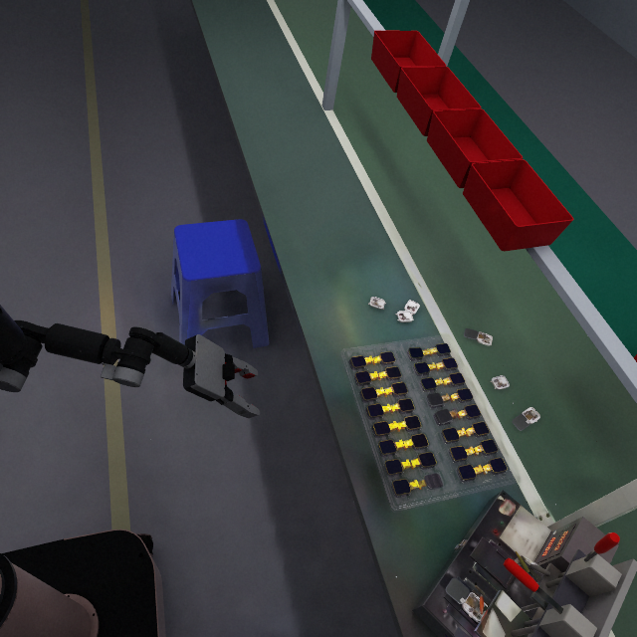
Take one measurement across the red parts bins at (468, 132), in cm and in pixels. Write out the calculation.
True size ≈ 16.4 cm
Edge pixels: (438, 158), (488, 116)
Size in the image = sqrt((488 - 438)^2 + (158 - 116)^2) = 65 px
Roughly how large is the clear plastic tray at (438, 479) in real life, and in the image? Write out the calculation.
True size ≈ 44.0 cm
Edge pixels: (404, 340), (455, 497)
Size in the image = sqrt((455 - 404)^2 + (497 - 340)^2) = 165 px
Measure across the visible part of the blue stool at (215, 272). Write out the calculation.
True size ≈ 43.1 cm
Edge pixels: (210, 221), (221, 327)
Size in the image = sqrt((221 - 210)^2 + (327 - 221)^2) = 107 px
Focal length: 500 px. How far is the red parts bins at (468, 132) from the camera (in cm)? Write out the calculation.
Depth = focal length * true size / size in the image = 500 * 16.4 / 65 = 126.2 cm
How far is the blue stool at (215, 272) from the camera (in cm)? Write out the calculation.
Depth = focal length * true size / size in the image = 500 * 43.1 / 107 = 201.4 cm
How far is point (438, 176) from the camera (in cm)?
195.1
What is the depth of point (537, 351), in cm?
149.0
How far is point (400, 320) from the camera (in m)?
1.476
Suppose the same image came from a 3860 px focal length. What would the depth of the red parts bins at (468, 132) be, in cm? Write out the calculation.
Depth = focal length * true size / size in the image = 3860 * 16.4 / 65 = 973.9 cm
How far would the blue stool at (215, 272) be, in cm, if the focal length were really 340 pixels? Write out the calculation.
Depth = focal length * true size / size in the image = 340 * 43.1 / 107 = 137.0 cm
